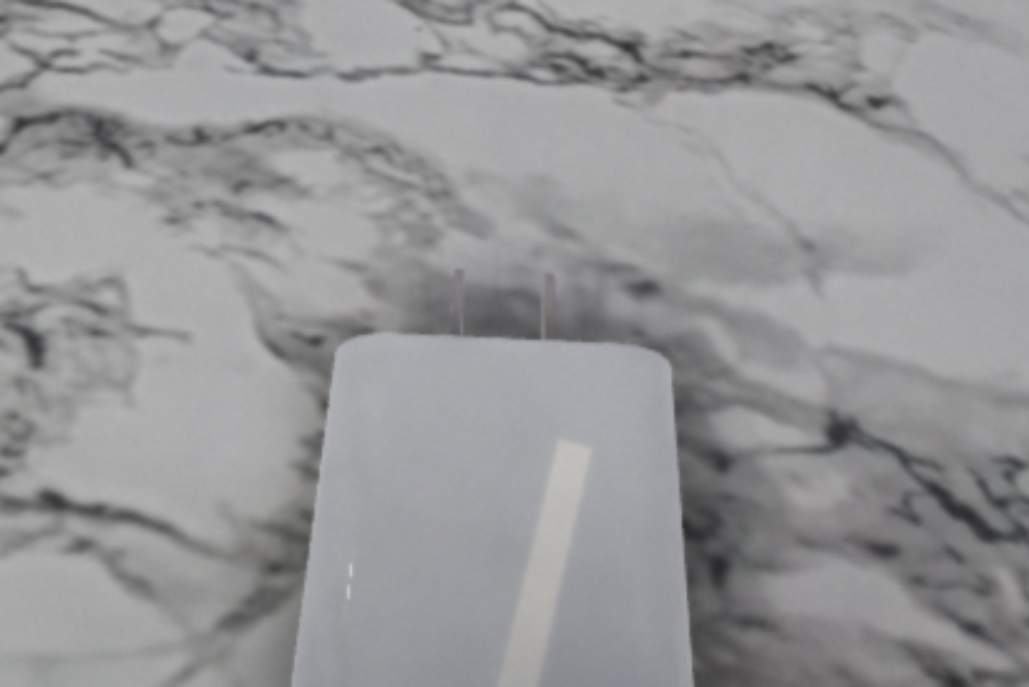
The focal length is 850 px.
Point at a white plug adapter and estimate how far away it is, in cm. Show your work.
Position in the image: (423, 610)
Endpoints: (317, 491), (681, 509)
Size in the image = sqrt((681 - 317)**2 + (509 - 491)**2) = 364 px
True size ~ 4.1 cm
Depth = focal length * true size / size in the image = 850 * 4.1 / 364 = 9.6 cm
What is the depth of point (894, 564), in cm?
11.7
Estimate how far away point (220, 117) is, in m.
0.154
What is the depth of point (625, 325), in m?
0.135
